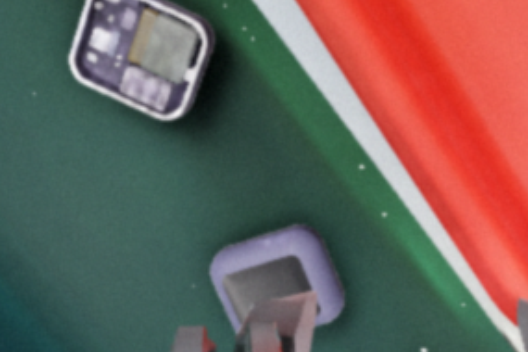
Q: Distance the end effector must still advance to draw even with pixel [243, 291]?
A) 35 millimetres B) 21 millimetres C) 92 millimetres D) 57 millimetres
A: D) 57 millimetres
Q: For pixel [243, 291], what's the left/right correction for the gripper?
A) left 61 millimetres B) right 61 millimetres
A: A) left 61 millimetres
